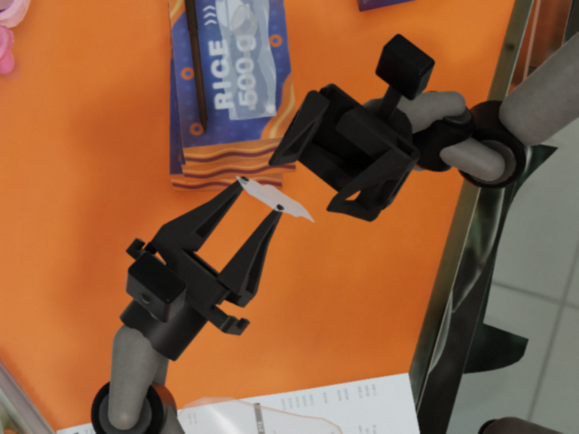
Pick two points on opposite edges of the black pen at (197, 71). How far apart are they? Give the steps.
Real size ≈ 9.4 cm
Edge pixels: (193, 35), (205, 133)
Size in the image = √((205 - 193)² + (133 - 35)²) = 99 px
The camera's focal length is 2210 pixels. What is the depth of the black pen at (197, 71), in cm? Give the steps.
Depth = focal length · real size / size in the image = 2210 · 9.4 / 99 = 209.8 cm
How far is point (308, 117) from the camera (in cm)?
184.6
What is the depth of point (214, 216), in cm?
174.3
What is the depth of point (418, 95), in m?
1.931
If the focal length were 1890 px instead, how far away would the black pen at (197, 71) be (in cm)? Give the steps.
Depth = focal length · real size / size in the image = 1890 · 9.4 / 99 = 179.5 cm
